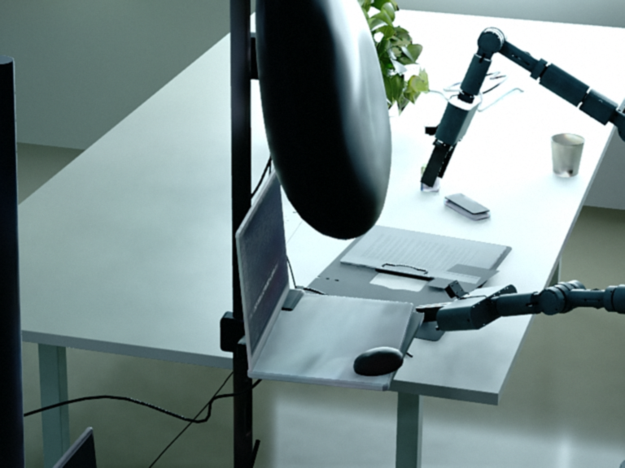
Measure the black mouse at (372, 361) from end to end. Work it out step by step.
Physical span ≈ 8.6 cm
Opposite edges: (354, 361), (403, 361)
Span in the image = 403 - 354 = 49 px
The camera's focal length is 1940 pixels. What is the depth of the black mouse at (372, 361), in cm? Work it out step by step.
Depth = focal length * physical span / span in the image = 1940 * 8.6 / 49 = 340.5 cm
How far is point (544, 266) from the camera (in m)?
4.054
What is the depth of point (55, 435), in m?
4.123
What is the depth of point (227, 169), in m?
4.557
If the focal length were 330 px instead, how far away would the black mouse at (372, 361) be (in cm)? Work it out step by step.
Depth = focal length * physical span / span in the image = 330 * 8.6 / 49 = 57.9 cm
